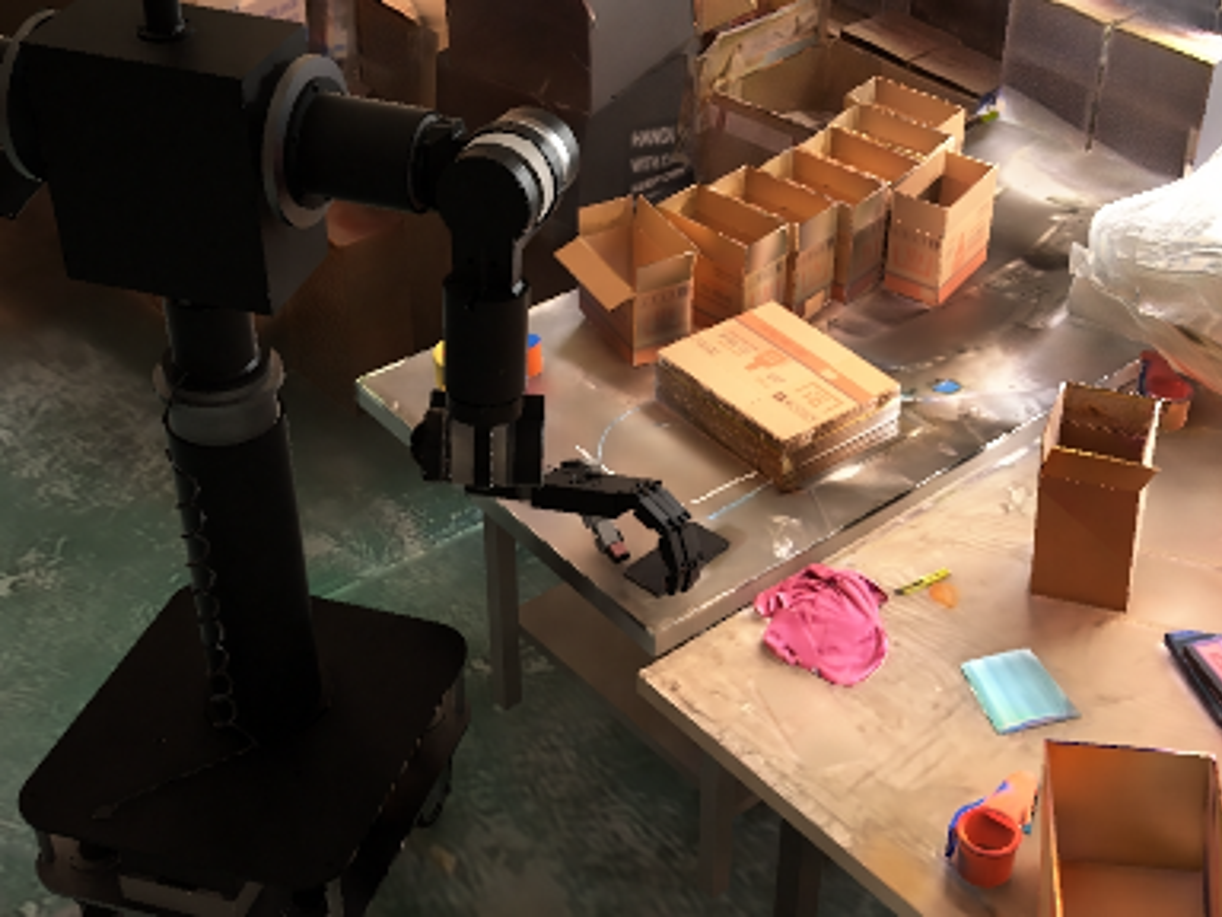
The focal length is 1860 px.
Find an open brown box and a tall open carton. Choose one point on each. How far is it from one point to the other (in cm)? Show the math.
Open brown box: at (854, 275), depth: about 334.7 cm
Tall open carton: at (1102, 495), depth: about 268.0 cm
Gap across the image: about 51.4 cm
Depth gap = 334.7 - 268.0 = 66.7 cm
Straight-line distance = sqrt(gap across the image^2 + depth gap^2) = sqrt(51.4^2 + 66.7^2) = 84.2 cm
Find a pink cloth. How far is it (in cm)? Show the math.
Location: (816, 638)
Edge pixels: (763, 592), (887, 645)
Apparent span = sqrt((887 - 763)^2 + (645 - 592)^2) = 135 px
Real span: about 20.4 cm
Distance = focal length * real span / apparent span = 1860 * 20.4 / 135 = 281.1 cm
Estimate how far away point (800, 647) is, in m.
2.67
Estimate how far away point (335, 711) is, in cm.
299.8
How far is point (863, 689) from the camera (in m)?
2.63
